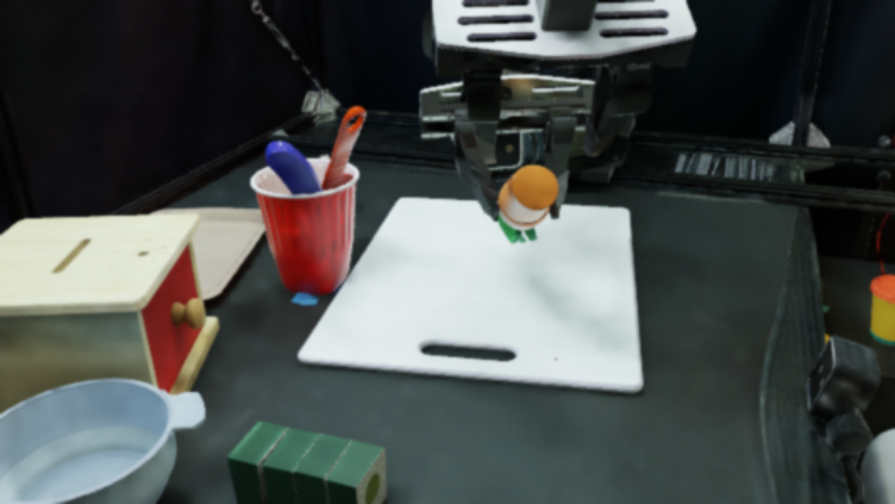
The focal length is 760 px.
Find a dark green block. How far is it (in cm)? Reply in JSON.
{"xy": [365, 473], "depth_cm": 45.1}
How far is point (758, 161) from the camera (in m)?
1.057
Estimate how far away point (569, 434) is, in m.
0.540
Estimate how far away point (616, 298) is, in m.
0.700
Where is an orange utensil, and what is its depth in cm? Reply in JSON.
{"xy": [346, 147], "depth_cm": 66.6}
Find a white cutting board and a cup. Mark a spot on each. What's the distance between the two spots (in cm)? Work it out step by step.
White cutting board: at (586, 251), depth ≈ 79.3 cm
Cup: at (292, 230), depth ≈ 68.9 cm
Difference in the image plane ≈ 28.4 cm
Depth difference = 79.3 − 68.9 = 10.4 cm
Distance = √(difference in the image plane² + depth difference²) = √(28.4² + 10.4²) = 30.2 cm
